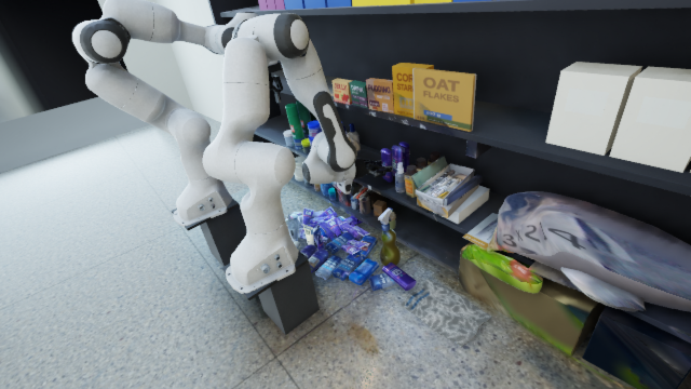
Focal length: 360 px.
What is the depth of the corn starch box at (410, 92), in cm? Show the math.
Actual size ≈ 15.5 cm
Endpoints: (408, 116), (413, 63)
Size in pixels = sqrt((413 - 408)^2 + (116 - 63)^2) = 53 px
Depth = focal length * actual size / size in pixels = 360 * 15.5 / 53 = 105.3 cm
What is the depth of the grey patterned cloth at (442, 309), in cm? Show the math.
Actual size ≈ 23.5 cm
Endpoints: (414, 291), (477, 332)
Size in pixels = sqrt((477 - 414)^2 + (332 - 291)^2) = 75 px
Depth = focal length * actual size / size in pixels = 360 * 23.5 / 75 = 112.8 cm
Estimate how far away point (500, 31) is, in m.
1.01
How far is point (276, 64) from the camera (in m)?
1.30
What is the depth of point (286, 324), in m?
1.14
